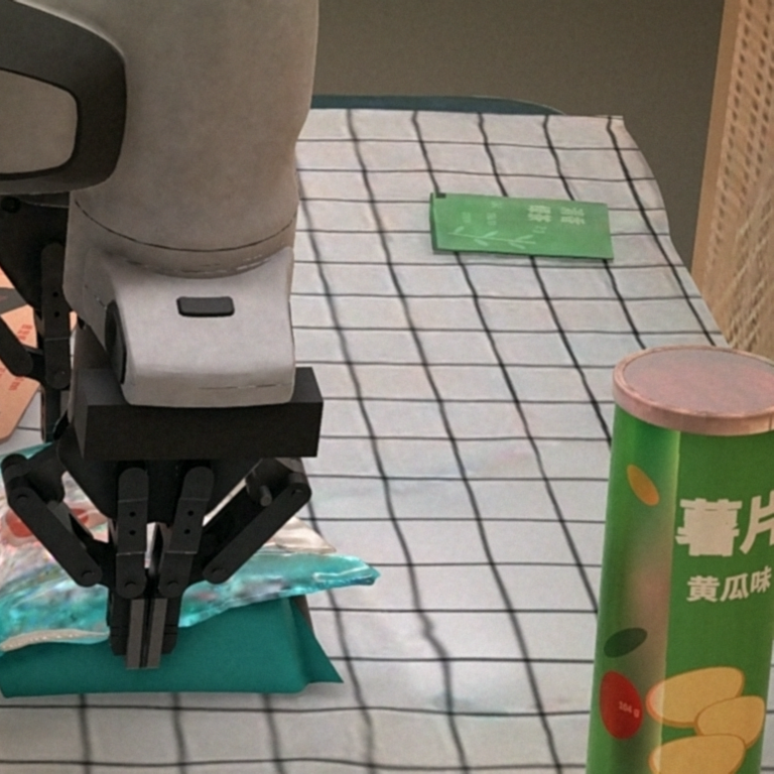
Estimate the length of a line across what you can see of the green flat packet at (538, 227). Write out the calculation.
True size ≈ 10.0 cm
Edges: (429, 220), (610, 232)
Size in the image = √((610 − 429)² + (232 − 220)²) = 181 px
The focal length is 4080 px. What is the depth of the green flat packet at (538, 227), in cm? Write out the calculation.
Distance from the camera = focal length × true size / size in the image = 4080 × 10.0 / 181 = 225.4 cm
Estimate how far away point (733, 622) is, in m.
1.525
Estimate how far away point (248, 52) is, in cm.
149.2
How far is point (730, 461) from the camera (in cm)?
149.7
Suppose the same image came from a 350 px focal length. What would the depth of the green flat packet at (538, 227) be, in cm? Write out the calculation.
Distance from the camera = focal length × true size / size in the image = 350 × 10.0 / 181 = 19.3 cm
